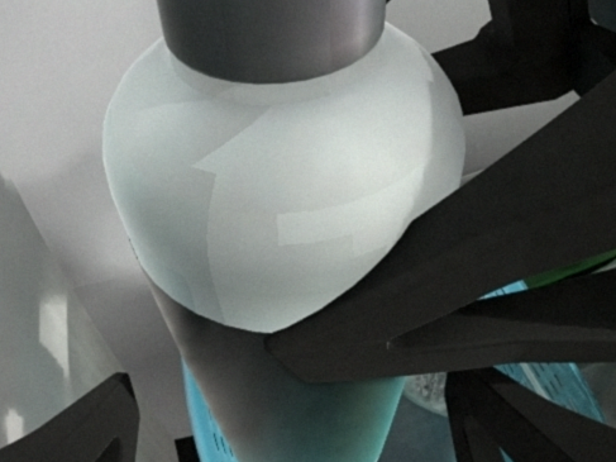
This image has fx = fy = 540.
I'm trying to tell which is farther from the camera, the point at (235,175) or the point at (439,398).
The point at (439,398)

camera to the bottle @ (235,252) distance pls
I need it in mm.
55 millimetres

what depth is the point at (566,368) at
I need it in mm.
260 millimetres

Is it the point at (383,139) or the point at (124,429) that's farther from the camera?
The point at (124,429)

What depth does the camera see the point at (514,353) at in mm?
73 millimetres

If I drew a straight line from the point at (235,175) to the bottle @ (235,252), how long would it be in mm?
8 millimetres

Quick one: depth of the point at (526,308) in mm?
73 millimetres

